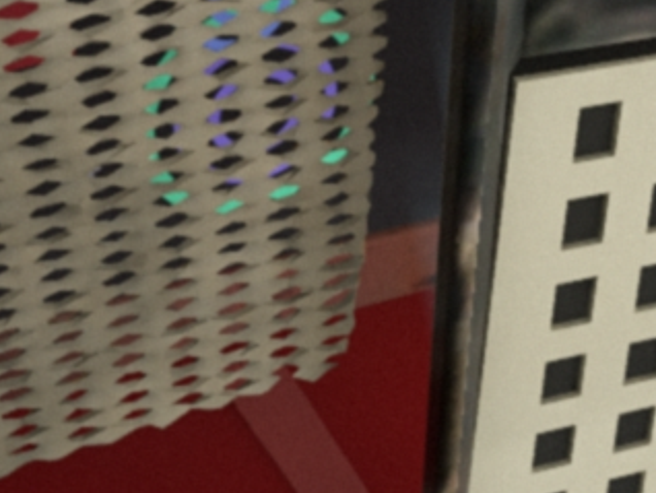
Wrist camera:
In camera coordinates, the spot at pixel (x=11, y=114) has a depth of 6.0 inches.
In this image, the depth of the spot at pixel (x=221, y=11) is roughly 6.1 inches.
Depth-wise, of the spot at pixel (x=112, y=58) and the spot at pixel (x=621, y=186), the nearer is the spot at pixel (x=112, y=58).
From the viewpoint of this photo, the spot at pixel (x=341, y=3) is 6.3 inches away.
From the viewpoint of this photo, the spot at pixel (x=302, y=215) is 6.9 inches away.
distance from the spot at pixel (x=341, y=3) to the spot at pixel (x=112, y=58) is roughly 1.0 inches
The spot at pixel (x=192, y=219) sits 6.7 inches from the camera.
